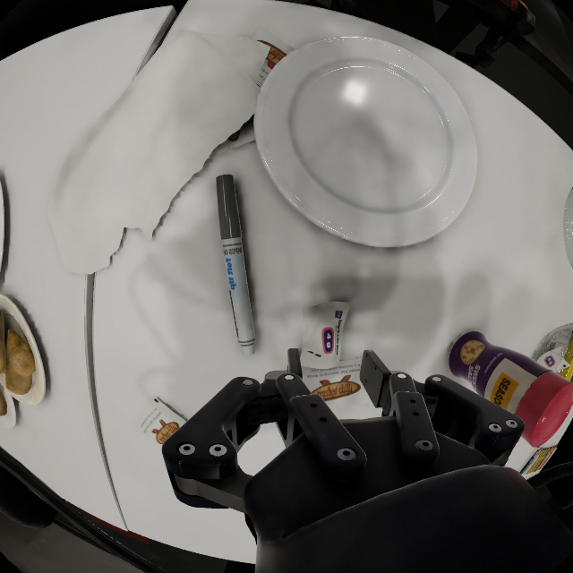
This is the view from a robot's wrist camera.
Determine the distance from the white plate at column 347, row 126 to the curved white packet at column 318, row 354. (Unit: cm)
17.7
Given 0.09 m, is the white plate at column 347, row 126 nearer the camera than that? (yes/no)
no
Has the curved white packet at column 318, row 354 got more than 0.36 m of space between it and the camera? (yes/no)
no
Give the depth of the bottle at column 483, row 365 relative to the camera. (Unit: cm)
16.4
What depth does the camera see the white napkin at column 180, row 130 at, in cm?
17.4
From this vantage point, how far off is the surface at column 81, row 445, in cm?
23.3
